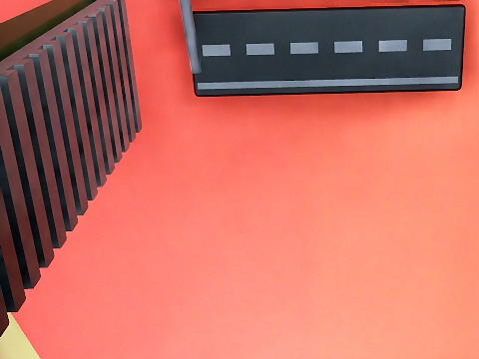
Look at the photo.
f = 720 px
**Question:** how much further forward from fingertips to the spot at [338, 310]
(in inches) Use a full sentence.
**Answer:** The along-axis distance from the fingertips to the spot at [338, 310] works out to 0.7 in.

**Question:** From the wrist camera, does the spot at [220, 229] show up left or right of the gripper? Use a full sentence.
**Answer:** To center on the spot at [220, 229], the arm must translate left.

**Question:** Work out how much the end effector should move sideways and vertically to point at the spot at [338, 310]. (in inches) Use a full sentence.
**Answer:** For the TCP to aim directly at the spot at [338, 310], the required in-plane correction is 0.1 in to the right and 2.5 in down.

**Question:** Approach-axis distance from fingertips to the spot at [220, 229], please. (in inches) Use a full sentence.
**Answer:** Along the gripper's pointing direction, the spot at [220, 229] lies ahead of the fingertips by 0.7 in.

